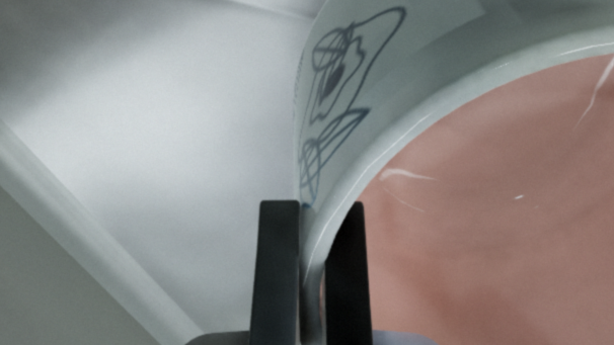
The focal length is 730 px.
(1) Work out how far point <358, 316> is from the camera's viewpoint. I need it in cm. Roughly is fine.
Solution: I'd estimate 11 cm.
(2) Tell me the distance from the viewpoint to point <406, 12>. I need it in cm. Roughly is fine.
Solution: Looks like 13 cm.
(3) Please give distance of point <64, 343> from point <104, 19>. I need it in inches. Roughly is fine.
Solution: Roughly 4 in in a straight line.
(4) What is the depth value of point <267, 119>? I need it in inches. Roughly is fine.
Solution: Close to 9 in.
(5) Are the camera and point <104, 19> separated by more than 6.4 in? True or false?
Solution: True
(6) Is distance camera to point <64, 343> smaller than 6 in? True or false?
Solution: False
